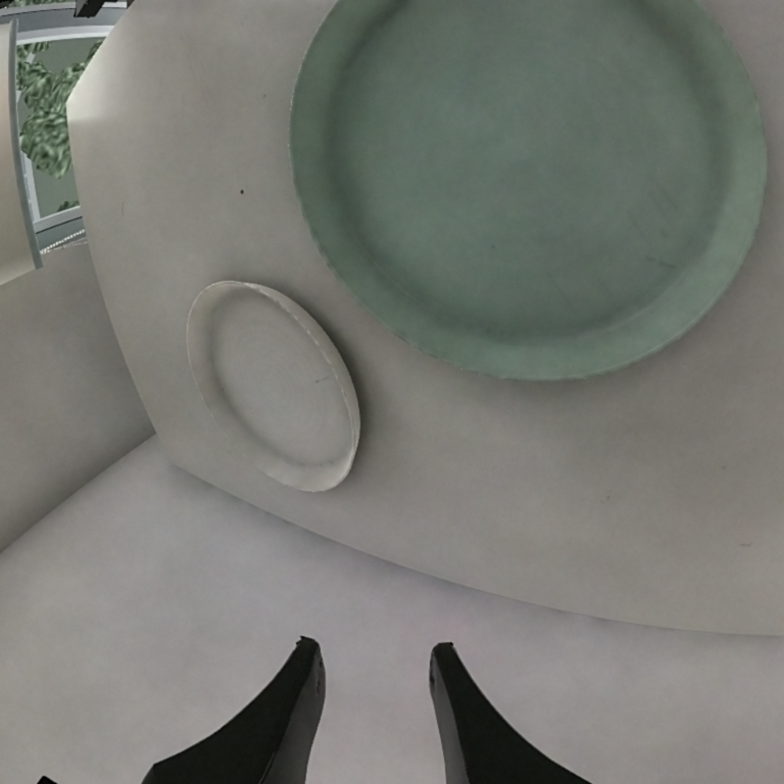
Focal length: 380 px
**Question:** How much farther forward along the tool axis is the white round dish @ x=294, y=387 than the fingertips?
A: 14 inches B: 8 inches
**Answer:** B

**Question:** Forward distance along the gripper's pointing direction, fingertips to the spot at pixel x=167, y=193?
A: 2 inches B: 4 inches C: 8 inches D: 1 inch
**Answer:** C

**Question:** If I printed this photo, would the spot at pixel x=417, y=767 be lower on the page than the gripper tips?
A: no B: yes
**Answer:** B

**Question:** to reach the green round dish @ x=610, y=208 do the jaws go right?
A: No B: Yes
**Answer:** B

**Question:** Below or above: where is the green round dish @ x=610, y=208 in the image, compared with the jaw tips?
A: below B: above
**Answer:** B

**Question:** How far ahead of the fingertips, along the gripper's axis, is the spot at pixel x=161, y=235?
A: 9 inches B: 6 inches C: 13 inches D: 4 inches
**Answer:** A

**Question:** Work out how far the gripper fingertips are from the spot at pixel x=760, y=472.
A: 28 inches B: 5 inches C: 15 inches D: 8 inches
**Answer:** D

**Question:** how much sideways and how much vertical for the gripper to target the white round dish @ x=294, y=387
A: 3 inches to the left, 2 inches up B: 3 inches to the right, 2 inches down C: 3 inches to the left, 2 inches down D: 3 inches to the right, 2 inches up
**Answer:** A

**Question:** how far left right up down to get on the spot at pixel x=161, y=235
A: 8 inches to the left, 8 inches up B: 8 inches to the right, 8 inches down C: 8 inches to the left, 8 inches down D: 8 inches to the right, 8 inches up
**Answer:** A

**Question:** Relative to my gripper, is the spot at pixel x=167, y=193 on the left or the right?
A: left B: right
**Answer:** A

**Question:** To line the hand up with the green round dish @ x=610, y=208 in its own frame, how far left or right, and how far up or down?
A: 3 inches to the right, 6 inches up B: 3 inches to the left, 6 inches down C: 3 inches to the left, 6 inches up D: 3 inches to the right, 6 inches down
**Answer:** A

